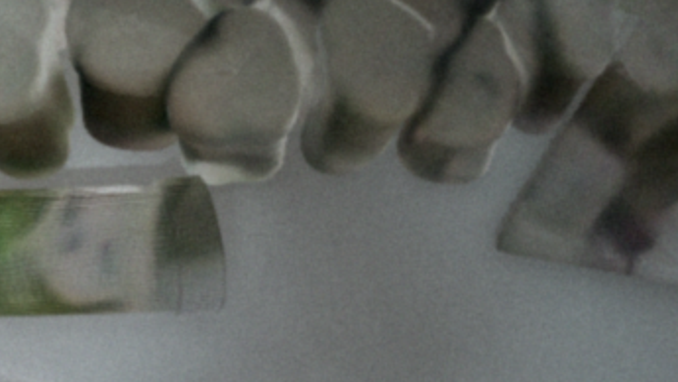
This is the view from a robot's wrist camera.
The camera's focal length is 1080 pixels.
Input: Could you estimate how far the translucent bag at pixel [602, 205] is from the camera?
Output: Somewhere near 45.7 cm.
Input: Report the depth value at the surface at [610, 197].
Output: Roughly 45.9 cm from the viewpoint.
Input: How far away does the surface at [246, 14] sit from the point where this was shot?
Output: Its depth is about 41.0 cm.
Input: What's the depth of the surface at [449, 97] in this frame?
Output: That's 40.9 cm.
